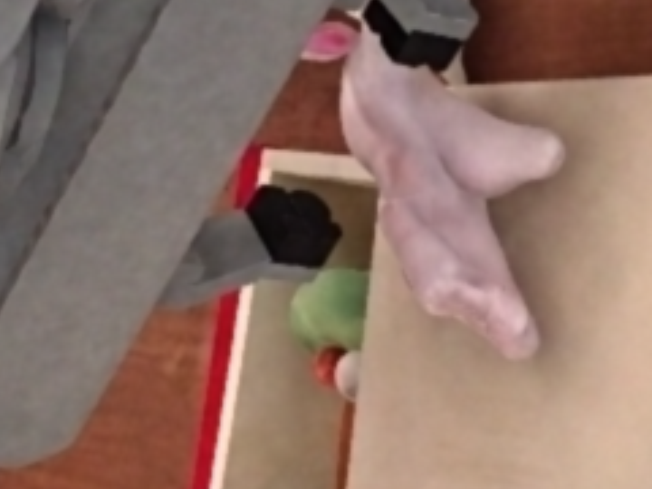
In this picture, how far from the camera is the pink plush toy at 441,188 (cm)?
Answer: 54.2 centimetres
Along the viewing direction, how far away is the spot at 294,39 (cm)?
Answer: 49.7 centimetres
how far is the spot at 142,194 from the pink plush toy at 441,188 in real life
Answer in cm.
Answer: 7.3 centimetres
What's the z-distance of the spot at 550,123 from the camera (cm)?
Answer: 53.8 centimetres
